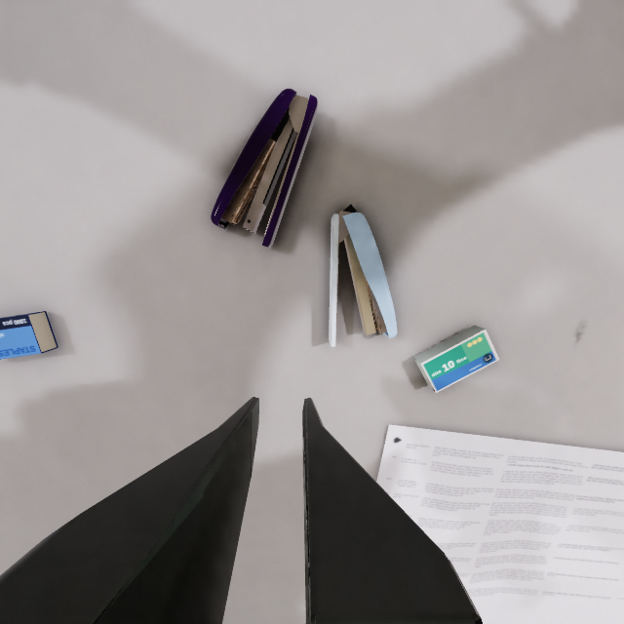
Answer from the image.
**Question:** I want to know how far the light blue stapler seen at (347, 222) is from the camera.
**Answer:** 16.8 cm

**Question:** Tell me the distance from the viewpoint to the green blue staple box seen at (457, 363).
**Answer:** 19.2 cm

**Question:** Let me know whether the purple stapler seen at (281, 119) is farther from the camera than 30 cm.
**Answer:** no

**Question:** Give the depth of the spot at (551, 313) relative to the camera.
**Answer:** 20.1 cm

